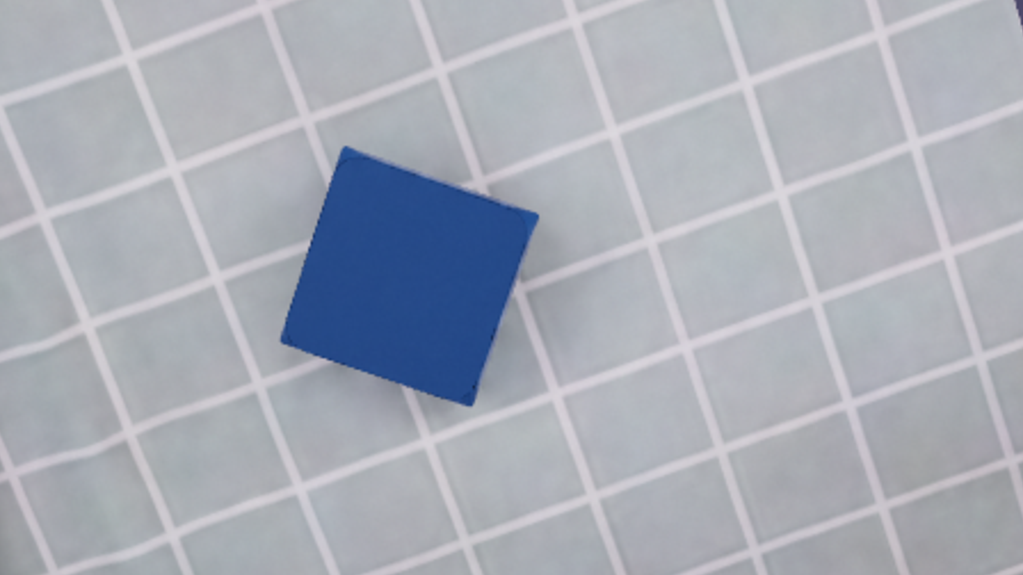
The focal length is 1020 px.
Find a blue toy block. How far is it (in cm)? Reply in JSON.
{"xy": [432, 309], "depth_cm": 28.5}
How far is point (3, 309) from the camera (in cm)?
34.1
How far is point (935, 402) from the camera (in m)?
0.353
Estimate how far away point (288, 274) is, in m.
0.343
